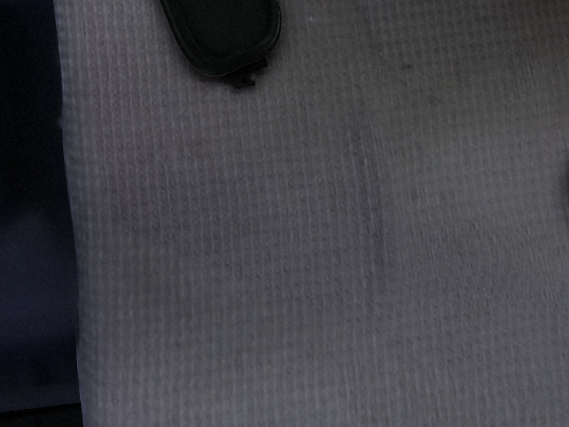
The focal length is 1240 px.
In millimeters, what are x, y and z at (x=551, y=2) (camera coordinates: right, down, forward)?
(230, -181, 1064)

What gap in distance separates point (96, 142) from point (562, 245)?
38.6cm

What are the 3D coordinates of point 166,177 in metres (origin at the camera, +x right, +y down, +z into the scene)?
(-0.094, -0.029, 0.990)

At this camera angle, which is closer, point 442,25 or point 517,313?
point 517,313

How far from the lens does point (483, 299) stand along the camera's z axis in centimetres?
98.5

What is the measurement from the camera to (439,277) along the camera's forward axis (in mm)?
986

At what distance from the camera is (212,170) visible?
3.265ft

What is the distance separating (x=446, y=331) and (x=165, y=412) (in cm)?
22.9

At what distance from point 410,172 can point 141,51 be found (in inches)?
9.51

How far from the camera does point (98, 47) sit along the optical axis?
1.015 m

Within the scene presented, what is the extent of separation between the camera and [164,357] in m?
0.949

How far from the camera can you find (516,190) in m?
1.013

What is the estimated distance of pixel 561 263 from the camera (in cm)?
99.9

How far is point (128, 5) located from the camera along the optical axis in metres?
1.029

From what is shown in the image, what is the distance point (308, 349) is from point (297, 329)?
1.7cm

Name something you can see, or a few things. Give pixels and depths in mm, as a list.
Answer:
- dark slipper (232, 15): 1017 mm

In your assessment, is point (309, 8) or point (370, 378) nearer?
point (370, 378)
